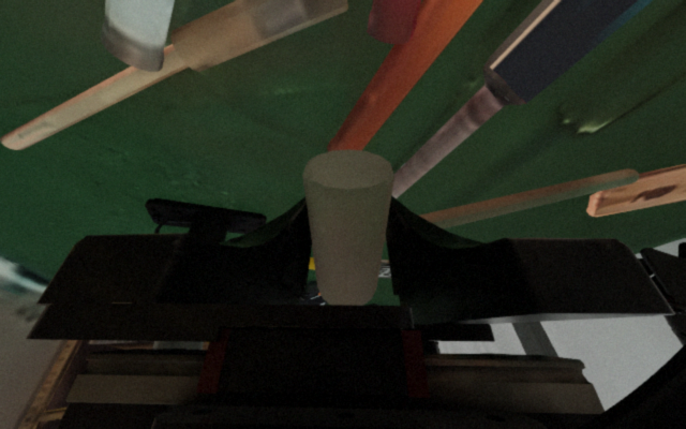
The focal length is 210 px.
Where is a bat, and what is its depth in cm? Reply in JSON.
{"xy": [513, 84], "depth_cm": 22.6}
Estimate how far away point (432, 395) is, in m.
0.032
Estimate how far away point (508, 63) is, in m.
0.204
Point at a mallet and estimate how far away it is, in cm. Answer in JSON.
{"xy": [341, 250], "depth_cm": 12.2}
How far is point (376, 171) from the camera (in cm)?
10.9
